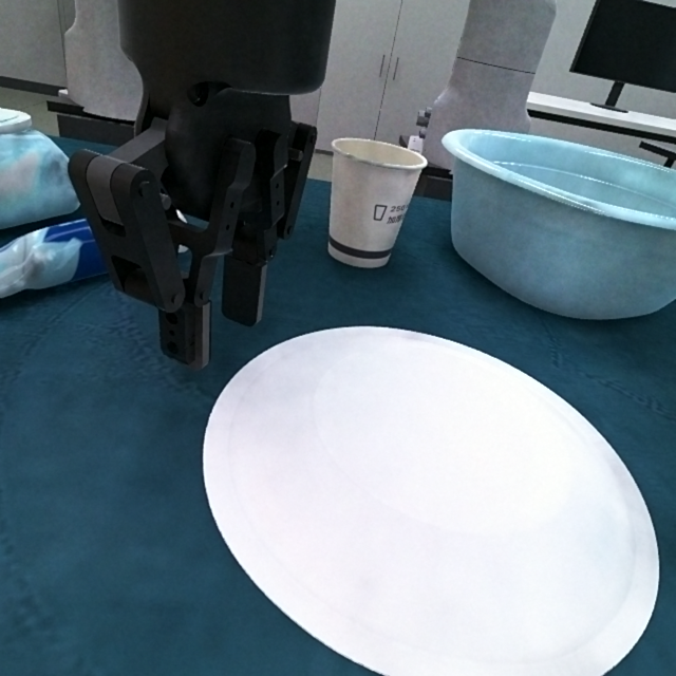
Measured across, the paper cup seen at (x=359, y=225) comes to 0.06 metres.
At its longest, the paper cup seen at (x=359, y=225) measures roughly 0.10 metres.
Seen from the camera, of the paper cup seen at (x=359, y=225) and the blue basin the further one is the paper cup.
